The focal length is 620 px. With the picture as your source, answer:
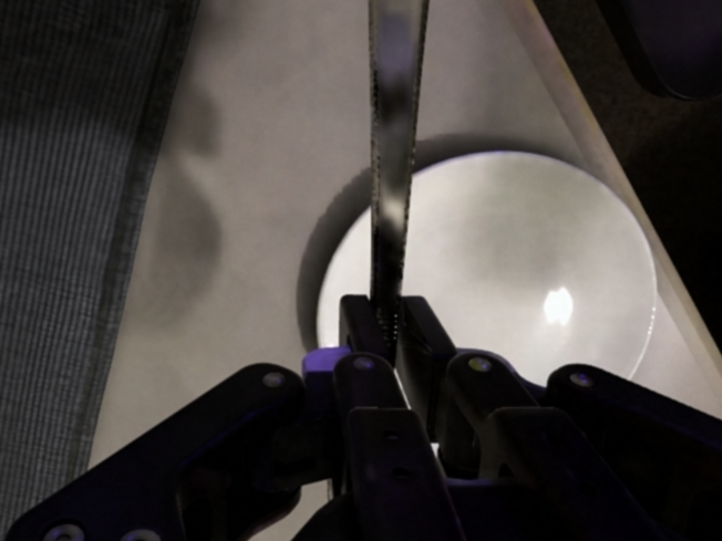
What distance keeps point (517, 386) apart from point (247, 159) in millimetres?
153

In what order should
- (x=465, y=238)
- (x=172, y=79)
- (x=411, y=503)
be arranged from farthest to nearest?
(x=465, y=238) → (x=172, y=79) → (x=411, y=503)

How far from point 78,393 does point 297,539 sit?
0.210m

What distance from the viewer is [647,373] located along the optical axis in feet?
0.974

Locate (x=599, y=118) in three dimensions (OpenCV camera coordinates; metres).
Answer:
(0.381, -0.247, 1.033)

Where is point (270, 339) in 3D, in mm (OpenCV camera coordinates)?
(-39, 29, 267)

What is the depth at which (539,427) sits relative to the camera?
0.330ft

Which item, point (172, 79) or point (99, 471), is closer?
point (99, 471)

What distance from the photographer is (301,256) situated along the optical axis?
0.255 meters

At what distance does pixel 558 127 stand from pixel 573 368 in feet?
0.480

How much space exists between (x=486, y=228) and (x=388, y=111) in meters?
0.115

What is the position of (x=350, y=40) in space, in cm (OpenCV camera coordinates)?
(-0.4, -8.6, 22.8)

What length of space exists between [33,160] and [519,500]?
0.211m

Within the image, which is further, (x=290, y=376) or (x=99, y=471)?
(x=290, y=376)

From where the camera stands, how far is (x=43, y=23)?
0.209 metres

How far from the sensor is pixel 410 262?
0.255 meters

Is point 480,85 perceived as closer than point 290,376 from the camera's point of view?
No

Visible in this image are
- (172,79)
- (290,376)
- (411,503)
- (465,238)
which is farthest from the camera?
(465,238)

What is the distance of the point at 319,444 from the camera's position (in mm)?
120

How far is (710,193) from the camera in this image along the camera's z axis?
110.5 cm

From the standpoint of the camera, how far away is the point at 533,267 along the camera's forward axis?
0.261 metres

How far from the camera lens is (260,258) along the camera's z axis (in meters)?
0.253

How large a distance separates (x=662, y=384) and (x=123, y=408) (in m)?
0.243
